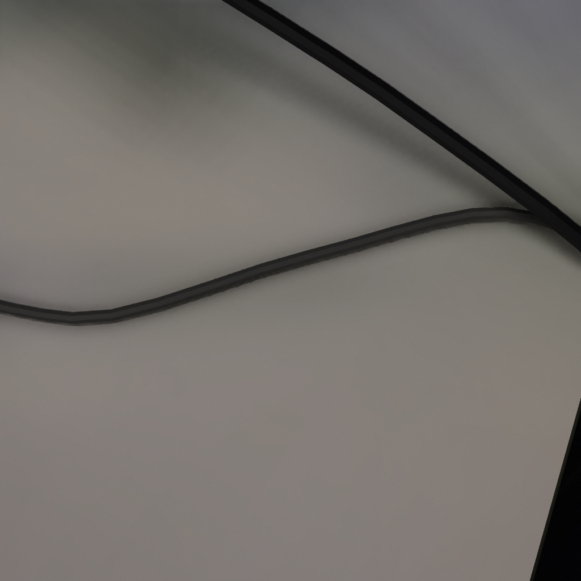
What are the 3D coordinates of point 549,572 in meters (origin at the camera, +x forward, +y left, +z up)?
(1.232, -0.170, -0.185)

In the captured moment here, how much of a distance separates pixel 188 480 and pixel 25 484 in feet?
0.133

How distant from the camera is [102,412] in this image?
18.55 inches

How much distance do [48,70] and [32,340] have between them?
0.279 ft

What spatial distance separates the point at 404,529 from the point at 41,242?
0.410 feet

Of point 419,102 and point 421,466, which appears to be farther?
point 419,102

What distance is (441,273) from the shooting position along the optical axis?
485 mm

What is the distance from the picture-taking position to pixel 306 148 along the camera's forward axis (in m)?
0.506

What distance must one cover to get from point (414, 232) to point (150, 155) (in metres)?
0.076

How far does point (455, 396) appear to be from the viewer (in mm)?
468

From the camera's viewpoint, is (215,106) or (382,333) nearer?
(382,333)

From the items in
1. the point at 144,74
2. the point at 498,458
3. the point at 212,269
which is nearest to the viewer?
the point at 498,458

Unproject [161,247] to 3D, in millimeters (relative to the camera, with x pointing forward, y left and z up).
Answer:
(493, 34, 11)

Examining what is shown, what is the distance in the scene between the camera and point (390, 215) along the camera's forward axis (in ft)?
1.622

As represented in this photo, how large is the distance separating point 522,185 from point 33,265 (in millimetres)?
130

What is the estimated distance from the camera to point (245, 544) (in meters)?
0.452

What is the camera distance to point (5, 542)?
1.494 ft

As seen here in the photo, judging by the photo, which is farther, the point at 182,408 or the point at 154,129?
the point at 154,129

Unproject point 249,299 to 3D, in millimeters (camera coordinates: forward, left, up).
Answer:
(484, 11, -2)

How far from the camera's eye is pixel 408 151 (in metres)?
0.504

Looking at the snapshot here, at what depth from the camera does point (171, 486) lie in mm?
460

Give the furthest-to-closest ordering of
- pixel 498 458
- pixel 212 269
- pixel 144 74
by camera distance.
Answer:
pixel 144 74 > pixel 212 269 > pixel 498 458

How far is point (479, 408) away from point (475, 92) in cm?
9.5
